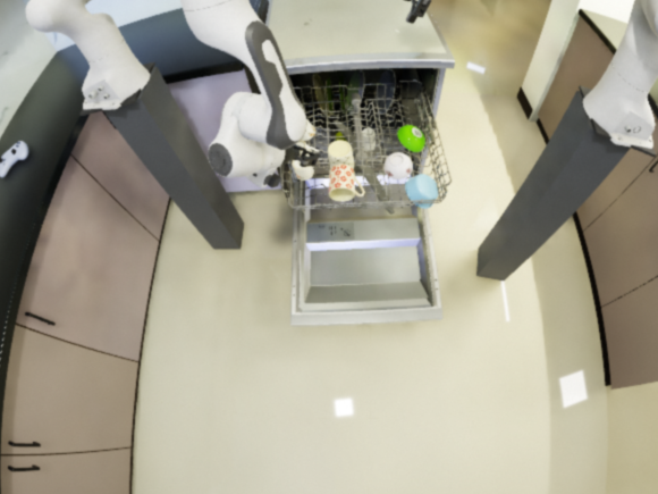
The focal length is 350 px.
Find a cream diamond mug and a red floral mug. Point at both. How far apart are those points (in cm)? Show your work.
Cream diamond mug: pixel (336, 155), depth ≈ 107.7 cm
Red floral mug: pixel (342, 181), depth ≈ 104.8 cm
Gap in the image plane ≈ 9.0 cm
Depth gap = 107.7 - 104.8 = 2.9 cm
Total distance = √(gap in the image plane² + depth gap²) = √(9.0² + 2.9²) = 9.5 cm
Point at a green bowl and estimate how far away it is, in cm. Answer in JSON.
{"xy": [416, 139], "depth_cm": 110.6}
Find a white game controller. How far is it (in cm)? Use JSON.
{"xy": [14, 153], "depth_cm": 96.8}
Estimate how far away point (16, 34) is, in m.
1.077
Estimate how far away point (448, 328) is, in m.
1.357
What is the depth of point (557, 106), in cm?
145.4
